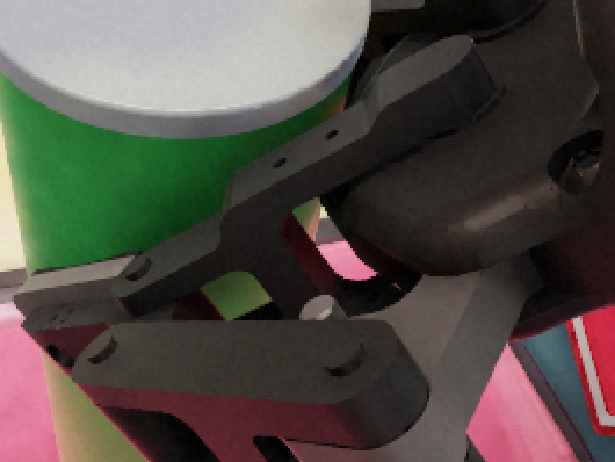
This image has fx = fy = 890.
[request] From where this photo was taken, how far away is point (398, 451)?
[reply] 9.6 cm
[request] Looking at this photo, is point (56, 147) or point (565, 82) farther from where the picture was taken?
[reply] Point (56, 147)
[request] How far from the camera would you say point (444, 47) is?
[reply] 12.8 cm
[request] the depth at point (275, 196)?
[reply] 13.1 cm
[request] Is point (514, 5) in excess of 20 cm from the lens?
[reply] No
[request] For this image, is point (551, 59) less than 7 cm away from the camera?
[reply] No
